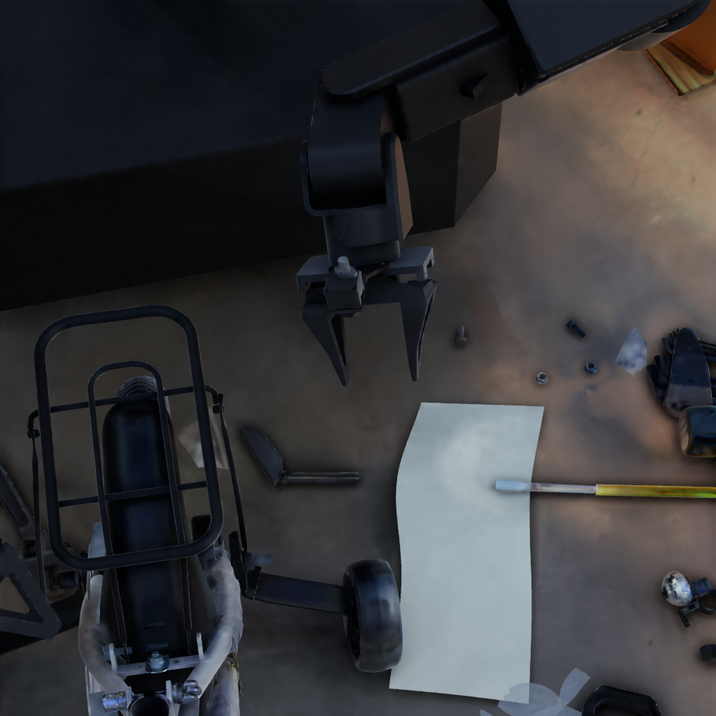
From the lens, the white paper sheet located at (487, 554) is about 1.76 m away.
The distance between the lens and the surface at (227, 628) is 1.43 m.
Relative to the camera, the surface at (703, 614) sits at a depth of 1.74 m.
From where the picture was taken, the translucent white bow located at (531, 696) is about 1.69 m away.
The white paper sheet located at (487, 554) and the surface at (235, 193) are 0.43 m apart.
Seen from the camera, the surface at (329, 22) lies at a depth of 1.78 m.
